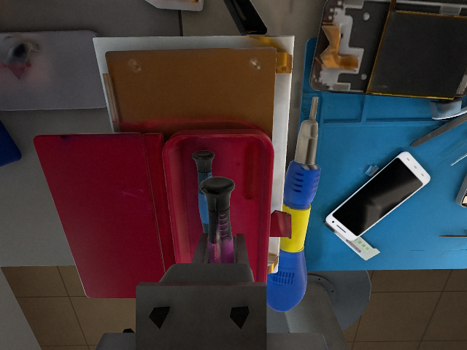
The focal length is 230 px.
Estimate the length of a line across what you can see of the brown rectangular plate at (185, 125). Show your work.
True size: about 14.1 cm
Edge pixels: (110, 126), (288, 124)
Apparent size = sqrt((288 - 110)^2 + (126 - 124)^2) = 178 px
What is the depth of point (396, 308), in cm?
142.4
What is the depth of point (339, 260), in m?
0.329
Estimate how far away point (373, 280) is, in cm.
133.8
